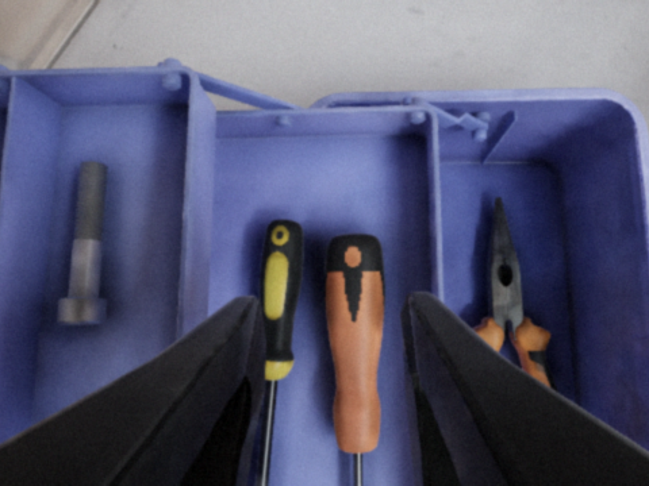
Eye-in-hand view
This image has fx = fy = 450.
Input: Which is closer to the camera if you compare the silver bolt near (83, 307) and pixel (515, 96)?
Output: silver bolt near (83, 307)
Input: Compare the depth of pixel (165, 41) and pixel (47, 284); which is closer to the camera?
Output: pixel (47, 284)
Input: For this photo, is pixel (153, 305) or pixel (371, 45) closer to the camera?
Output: pixel (153, 305)
